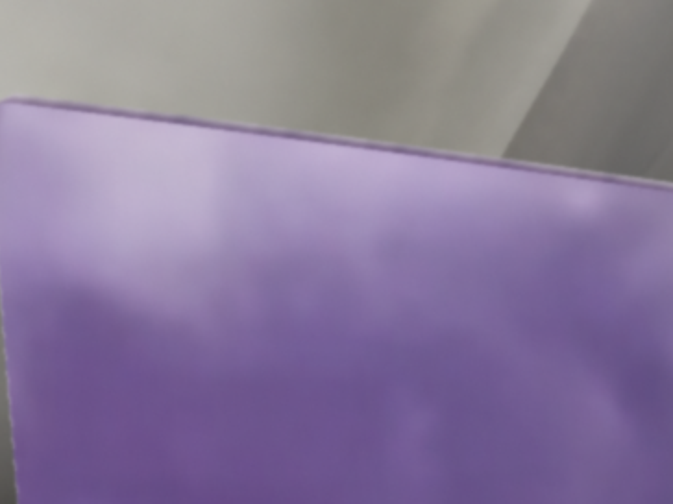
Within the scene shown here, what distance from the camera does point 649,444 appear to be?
0.09 meters

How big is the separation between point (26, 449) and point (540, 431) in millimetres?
47

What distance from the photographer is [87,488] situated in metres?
0.10

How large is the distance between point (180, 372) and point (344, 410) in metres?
0.01

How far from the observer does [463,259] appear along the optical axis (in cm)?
9.4

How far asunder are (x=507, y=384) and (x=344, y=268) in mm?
18

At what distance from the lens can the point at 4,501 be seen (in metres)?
0.13

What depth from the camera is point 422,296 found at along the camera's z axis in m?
0.10

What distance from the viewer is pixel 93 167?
96 mm

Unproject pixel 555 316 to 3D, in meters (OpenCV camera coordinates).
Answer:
(0.020, 0.006, 0.094)

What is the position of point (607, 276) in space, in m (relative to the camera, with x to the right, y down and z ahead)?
(0.025, 0.002, 0.094)

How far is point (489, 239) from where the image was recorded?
9.4 cm

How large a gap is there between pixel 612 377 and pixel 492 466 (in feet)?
0.04

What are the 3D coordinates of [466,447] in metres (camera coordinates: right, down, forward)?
(0.012, 0.018, 0.095)

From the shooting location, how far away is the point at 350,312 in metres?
0.10

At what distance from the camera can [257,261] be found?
9.5 cm

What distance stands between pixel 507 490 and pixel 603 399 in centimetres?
1.2
